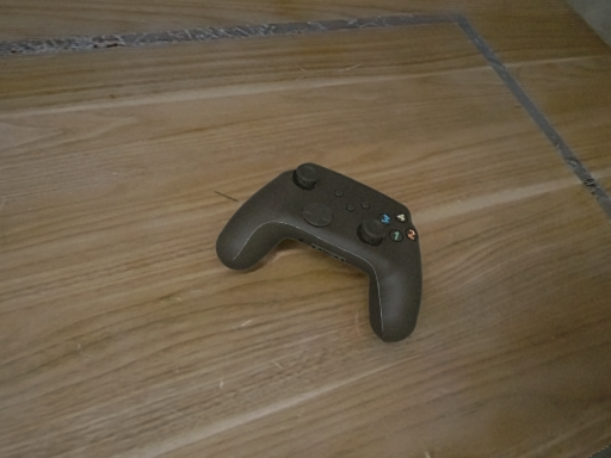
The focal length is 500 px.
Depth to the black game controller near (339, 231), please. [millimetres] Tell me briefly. Depth: 357 mm.
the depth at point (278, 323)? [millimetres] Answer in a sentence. The depth is 360 mm.
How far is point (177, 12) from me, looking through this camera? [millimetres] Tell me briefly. Roughly 515 mm from the viewpoint.
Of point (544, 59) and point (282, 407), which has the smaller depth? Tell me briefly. Point (282, 407), it seems.
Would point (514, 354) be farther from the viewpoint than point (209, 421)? Yep.
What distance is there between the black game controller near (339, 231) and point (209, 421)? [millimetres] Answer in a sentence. It's about 152 mm.
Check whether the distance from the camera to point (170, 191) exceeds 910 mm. Nope.
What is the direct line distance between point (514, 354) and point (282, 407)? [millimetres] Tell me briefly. Best guess: 193 mm.
